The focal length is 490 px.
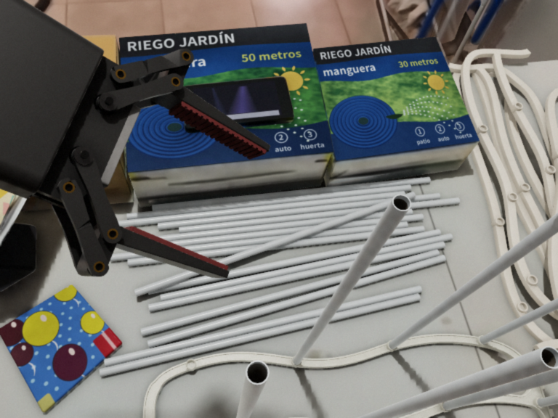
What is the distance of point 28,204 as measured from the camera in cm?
76.9

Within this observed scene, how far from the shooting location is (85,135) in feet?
0.906

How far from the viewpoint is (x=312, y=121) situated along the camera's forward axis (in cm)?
77.8

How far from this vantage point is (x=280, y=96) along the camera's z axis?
0.779 m

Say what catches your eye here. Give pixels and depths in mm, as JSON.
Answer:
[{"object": "white rod", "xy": [343, 291], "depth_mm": 411}, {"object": "blue balloon-patterned square", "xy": [65, 337], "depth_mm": 695}]

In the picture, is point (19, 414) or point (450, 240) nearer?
point (19, 414)

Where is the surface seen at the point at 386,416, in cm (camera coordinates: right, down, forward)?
(10.8, 20.9, 49.4)

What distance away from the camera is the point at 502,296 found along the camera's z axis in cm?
79.8

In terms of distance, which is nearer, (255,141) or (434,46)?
(255,141)

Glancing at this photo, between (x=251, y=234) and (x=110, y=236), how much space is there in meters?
0.523

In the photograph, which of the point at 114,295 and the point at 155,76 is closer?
the point at 155,76

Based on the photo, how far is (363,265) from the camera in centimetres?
35.6

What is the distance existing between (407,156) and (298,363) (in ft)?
1.247

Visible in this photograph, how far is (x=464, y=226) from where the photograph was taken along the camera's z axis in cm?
85.3

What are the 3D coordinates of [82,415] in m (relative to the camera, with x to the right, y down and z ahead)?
(-0.264, 0.278, 0.659)

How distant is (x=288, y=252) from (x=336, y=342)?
6.32 inches

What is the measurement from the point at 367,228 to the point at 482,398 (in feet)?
1.040

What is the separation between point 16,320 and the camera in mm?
699
